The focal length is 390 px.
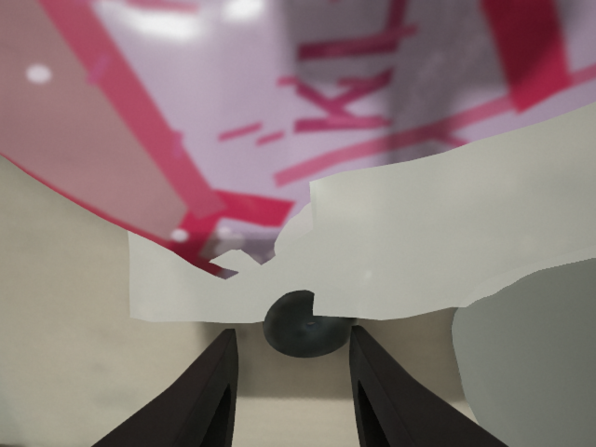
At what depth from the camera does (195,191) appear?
83mm

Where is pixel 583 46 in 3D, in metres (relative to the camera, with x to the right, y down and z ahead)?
(0.046, -0.029, 0.063)

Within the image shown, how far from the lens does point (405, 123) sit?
0.239 ft

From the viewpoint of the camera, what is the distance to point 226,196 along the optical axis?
0.277 feet

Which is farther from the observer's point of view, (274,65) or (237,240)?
(237,240)

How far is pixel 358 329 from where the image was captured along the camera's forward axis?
0.107 metres

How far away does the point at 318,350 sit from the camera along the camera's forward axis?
11.4cm

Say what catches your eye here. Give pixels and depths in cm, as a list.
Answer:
- black oval disc (315, 337): 11.1 cm

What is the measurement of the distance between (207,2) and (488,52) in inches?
1.81

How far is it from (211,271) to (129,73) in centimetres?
5.0

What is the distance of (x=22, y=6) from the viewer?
64mm

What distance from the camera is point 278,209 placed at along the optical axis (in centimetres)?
8.7

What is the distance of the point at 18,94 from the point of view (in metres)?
0.074

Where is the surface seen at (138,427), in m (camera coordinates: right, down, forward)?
(-0.026, 0.034, 0.064)

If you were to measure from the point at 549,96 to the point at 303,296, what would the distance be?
0.225ft

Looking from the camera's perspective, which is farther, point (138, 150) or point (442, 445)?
point (138, 150)

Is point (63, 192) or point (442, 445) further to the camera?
point (63, 192)

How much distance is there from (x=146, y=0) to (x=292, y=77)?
0.087ft
